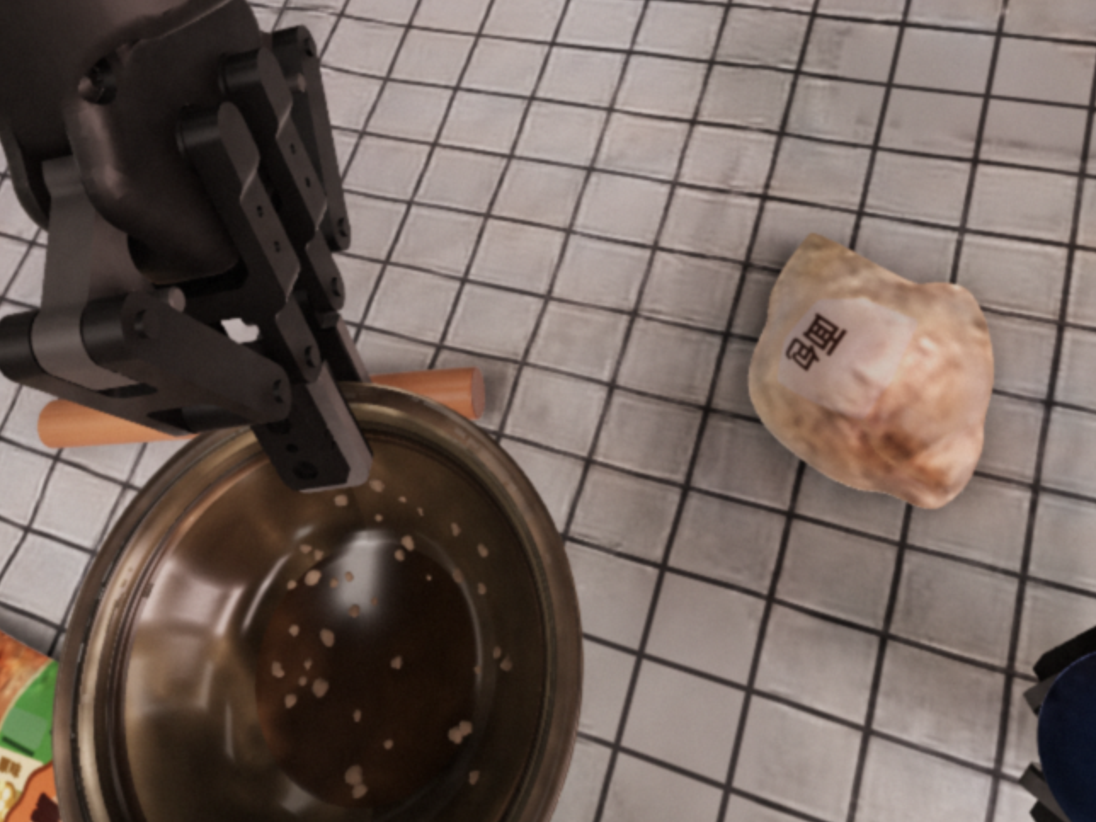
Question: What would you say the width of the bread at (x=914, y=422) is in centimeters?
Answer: Roughly 10 centimeters.

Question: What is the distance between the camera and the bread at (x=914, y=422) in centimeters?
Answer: About 41 centimeters from the camera.

